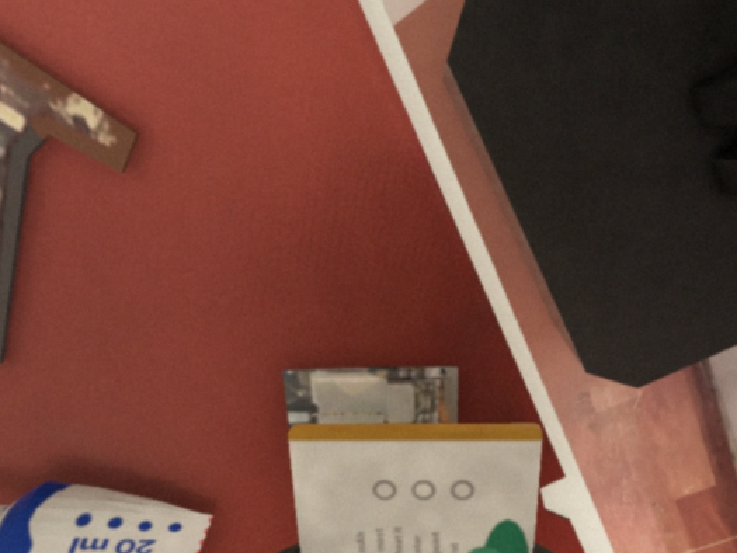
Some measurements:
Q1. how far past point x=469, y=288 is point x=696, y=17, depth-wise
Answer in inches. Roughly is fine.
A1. 18 inches

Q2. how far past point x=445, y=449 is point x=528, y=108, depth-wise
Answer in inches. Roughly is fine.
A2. 21 inches

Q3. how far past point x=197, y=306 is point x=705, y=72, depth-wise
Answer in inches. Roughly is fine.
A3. 18 inches

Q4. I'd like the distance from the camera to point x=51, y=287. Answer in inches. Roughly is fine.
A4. 6 inches

